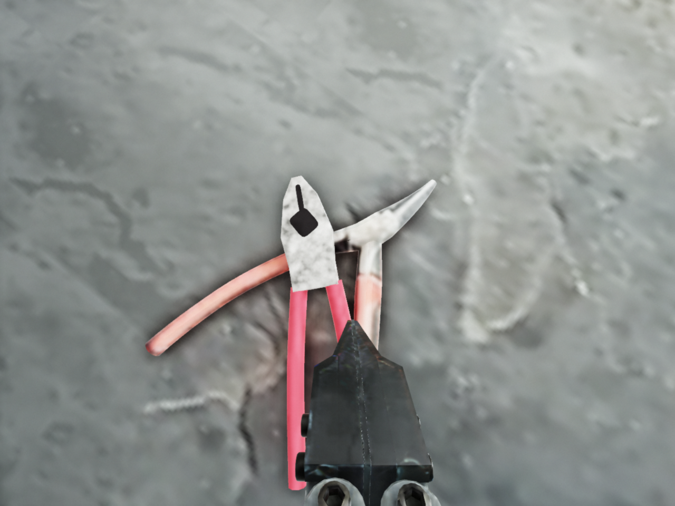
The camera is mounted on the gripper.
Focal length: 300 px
Q1. What is the remaining forward travel for the fingers to reach the spot at (366, 142)? Answer in a sentence.
A1. The axial distance from the jaws to the spot at (366, 142) is 11.4 centimetres.

Q2. What is the remaining forward travel for the fingers to reach the pliers located at (311, 254)? Answer in a sentence.
A2. The axial distance from the jaws to the pliers located at (311, 254) is 5.6 centimetres.

Q3. What is the remaining forward travel for the fingers to reach the spot at (319, 326)? Answer in a sentence.
A3. The axial distance from the jaws to the spot at (319, 326) is 5.9 centimetres.

